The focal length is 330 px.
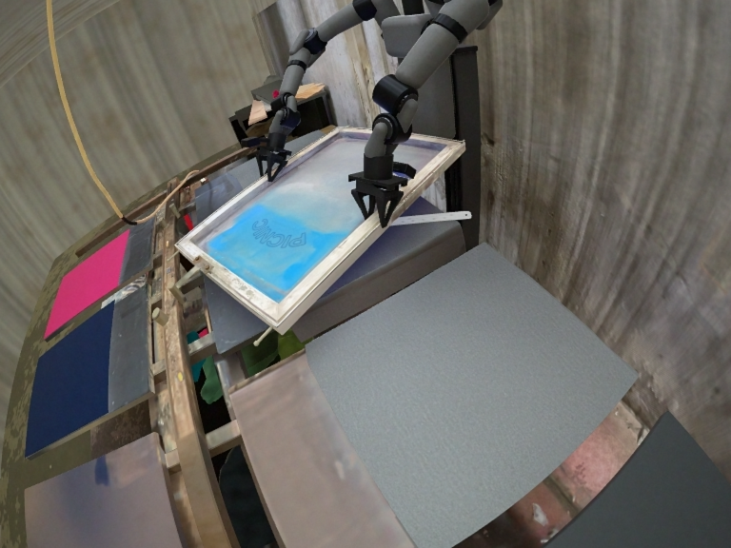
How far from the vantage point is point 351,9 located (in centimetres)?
78.0

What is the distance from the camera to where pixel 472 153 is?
1.073 m

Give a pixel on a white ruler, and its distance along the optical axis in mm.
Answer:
(455,216), 751 mm

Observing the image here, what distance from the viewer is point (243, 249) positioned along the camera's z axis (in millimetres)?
717

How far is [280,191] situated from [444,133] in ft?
1.736

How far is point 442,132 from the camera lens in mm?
924

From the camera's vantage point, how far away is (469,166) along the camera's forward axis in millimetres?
1104

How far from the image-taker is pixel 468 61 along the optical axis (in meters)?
0.831

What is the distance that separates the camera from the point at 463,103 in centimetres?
92.4

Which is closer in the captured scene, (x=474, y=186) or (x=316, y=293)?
(x=316, y=293)

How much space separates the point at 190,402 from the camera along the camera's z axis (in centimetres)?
53.0

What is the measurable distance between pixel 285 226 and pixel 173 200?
771 mm

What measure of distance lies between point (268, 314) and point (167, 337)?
0.332 meters

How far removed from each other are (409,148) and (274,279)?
0.552m

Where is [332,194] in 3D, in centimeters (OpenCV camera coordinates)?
(-8.2, -19.9, 79.4)

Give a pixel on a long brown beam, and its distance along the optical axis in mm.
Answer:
[202, 477], 423 mm

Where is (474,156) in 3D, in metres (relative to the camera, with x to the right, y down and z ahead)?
(0.396, -0.427, 1.085)

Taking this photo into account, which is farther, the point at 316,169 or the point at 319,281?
the point at 316,169

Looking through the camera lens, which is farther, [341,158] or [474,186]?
[474,186]
